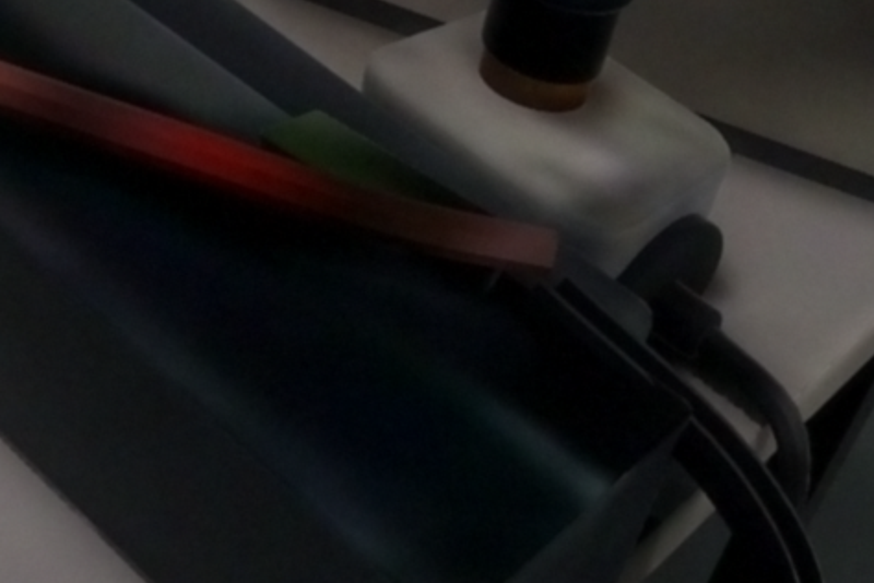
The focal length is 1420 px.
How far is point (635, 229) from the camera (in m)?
0.320
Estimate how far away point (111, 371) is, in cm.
23.5
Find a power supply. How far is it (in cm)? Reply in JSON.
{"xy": [264, 364], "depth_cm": 23.4}
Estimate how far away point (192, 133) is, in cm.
24.7
